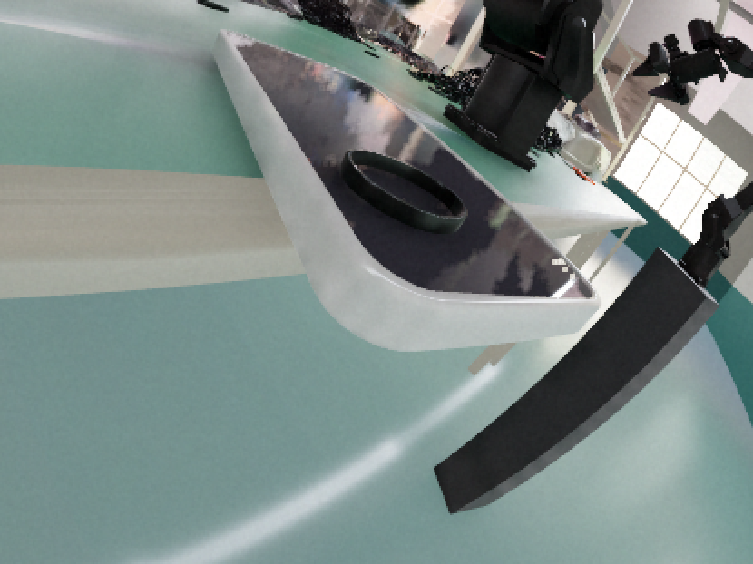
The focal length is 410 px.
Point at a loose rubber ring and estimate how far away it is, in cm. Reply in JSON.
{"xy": [352, 175], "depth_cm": 6.9}
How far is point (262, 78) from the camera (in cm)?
11.2
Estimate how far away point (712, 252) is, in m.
0.49
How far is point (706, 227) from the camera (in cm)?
49.8
